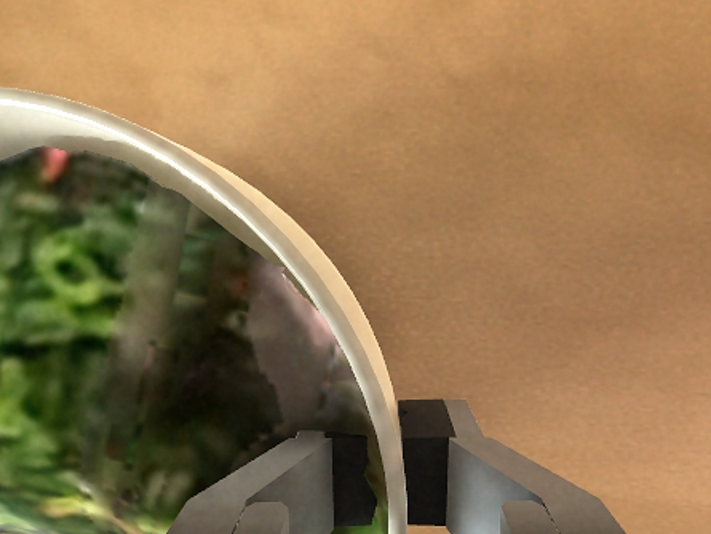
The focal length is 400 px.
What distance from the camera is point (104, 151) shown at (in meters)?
0.089

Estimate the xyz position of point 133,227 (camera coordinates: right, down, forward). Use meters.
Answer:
(-0.038, -0.007, 0.072)

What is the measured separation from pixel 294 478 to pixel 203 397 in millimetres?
24

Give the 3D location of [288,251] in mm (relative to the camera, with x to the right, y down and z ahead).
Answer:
(-10, -2, 59)

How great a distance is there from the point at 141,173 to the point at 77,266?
0.83 inches

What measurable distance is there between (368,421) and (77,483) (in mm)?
55

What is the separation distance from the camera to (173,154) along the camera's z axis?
0.061 meters

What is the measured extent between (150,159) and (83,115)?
2.5 centimetres

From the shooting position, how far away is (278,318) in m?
0.070

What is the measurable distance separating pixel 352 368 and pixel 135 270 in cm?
4.2

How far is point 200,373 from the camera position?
0.074 metres

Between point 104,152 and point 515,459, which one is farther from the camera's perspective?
point 104,152

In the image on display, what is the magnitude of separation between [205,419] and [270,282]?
0.028 metres

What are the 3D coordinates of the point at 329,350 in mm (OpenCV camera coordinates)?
(-4, 15, 69)

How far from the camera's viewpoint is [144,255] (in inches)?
2.82

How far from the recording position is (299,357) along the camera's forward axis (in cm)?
7.1

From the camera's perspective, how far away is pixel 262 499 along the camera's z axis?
5.6cm

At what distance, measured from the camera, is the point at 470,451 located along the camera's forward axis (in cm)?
6.3

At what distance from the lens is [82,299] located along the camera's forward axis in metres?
0.074
